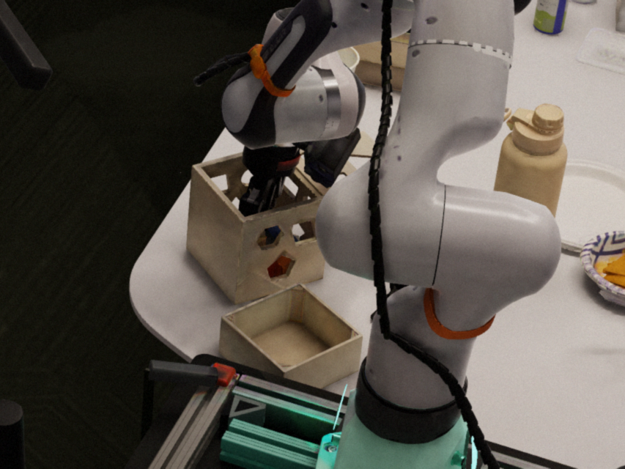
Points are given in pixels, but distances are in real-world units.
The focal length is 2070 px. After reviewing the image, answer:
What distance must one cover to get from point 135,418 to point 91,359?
176mm

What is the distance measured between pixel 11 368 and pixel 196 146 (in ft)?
2.617

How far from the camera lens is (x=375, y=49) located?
3.210 meters

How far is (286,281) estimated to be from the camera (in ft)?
9.250

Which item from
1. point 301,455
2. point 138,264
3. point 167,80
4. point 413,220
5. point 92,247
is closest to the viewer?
point 413,220

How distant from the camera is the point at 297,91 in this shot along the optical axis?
2.555 meters

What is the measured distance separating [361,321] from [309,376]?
0.177 m

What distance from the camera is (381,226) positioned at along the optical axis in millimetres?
2113

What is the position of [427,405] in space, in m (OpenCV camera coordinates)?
(0.124, 0.185, 2.238)

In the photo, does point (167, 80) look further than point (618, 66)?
Yes

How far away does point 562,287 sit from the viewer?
2.890 m

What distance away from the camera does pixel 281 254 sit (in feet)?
9.137

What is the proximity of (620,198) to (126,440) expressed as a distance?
3.444 feet

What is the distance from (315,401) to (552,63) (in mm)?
1088

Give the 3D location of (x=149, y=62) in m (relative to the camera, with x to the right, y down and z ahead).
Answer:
(-0.361, -0.381, 4.601)

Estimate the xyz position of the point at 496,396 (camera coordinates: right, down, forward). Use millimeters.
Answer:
(239, 210, 2696)

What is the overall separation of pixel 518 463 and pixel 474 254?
1.272 feet

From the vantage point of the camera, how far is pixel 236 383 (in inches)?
97.56

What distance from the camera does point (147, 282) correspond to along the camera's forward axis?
281.7 cm

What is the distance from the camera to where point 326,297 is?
2.825 meters

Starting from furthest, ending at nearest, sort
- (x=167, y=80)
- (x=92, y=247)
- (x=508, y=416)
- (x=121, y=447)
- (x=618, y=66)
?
(x=167, y=80), (x=92, y=247), (x=121, y=447), (x=618, y=66), (x=508, y=416)

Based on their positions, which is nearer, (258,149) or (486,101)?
(486,101)

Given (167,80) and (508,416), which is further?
(167,80)
